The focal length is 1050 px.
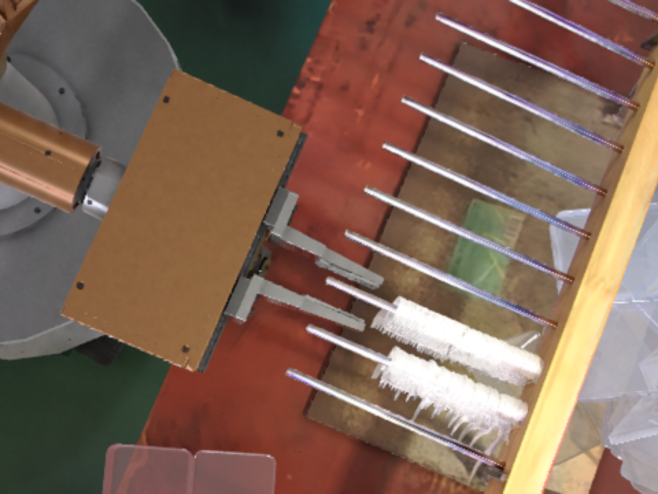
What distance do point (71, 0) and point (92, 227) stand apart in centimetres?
31.2

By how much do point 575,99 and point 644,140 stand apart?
0.576ft

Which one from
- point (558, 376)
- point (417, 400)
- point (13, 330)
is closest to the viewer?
point (558, 376)

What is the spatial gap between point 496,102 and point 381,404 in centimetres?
23.7

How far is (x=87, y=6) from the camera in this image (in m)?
1.382

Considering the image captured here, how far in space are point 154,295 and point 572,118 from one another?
35.5cm

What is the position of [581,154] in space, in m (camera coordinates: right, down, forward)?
(0.183, -0.067, 0.768)

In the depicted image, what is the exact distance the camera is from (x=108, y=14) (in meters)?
1.378

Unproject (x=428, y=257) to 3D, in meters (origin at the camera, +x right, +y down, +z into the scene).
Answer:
(0.071, 0.007, 0.758)

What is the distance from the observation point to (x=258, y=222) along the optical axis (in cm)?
60.1

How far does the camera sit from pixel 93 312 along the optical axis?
22.89 inches

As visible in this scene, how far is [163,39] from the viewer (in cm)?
136.8

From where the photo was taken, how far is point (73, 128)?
1.337 metres

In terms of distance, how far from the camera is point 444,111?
2.557 feet

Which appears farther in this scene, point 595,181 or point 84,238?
point 84,238

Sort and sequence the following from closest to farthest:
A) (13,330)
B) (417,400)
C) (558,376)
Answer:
(558,376)
(417,400)
(13,330)

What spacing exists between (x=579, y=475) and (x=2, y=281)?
0.834m

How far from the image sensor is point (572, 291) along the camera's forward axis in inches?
23.62

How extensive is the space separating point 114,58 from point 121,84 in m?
0.038

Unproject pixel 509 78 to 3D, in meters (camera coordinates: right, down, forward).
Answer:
(0.133, -0.124, 0.782)

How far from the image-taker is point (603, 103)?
77.6 centimetres

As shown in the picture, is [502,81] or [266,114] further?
[502,81]

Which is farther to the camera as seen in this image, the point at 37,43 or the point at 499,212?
the point at 37,43
